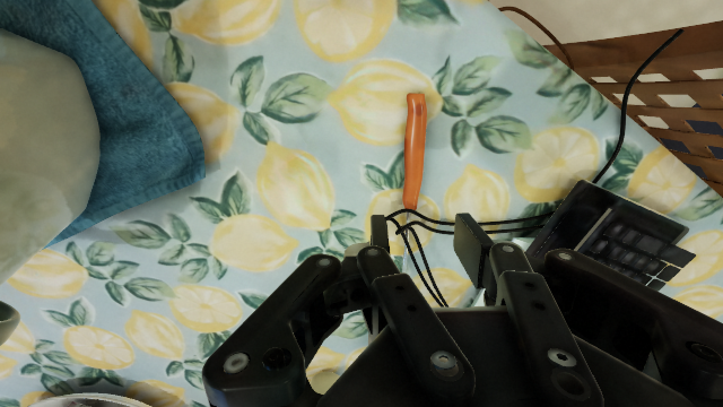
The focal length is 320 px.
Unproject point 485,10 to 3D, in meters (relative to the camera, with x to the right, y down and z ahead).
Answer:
(0.092, -0.143, 0.236)

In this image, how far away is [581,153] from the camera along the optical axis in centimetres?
28.9

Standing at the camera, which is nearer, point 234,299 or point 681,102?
point 234,299

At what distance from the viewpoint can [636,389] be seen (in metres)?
0.069

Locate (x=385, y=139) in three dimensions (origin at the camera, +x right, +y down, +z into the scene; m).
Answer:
(0.021, -0.056, 0.278)

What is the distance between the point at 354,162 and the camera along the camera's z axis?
0.286 metres

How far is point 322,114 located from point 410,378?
23.0 cm

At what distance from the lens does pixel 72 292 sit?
0.344 m

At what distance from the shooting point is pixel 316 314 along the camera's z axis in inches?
4.86

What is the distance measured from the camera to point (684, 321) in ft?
0.275

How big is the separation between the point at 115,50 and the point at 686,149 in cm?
153.6

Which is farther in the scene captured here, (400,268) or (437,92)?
(400,268)

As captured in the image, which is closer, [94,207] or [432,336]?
[432,336]

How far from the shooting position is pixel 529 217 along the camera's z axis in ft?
1.028

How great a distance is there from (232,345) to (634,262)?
380 millimetres

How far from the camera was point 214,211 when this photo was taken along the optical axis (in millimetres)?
305

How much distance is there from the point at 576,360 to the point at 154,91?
30.4cm
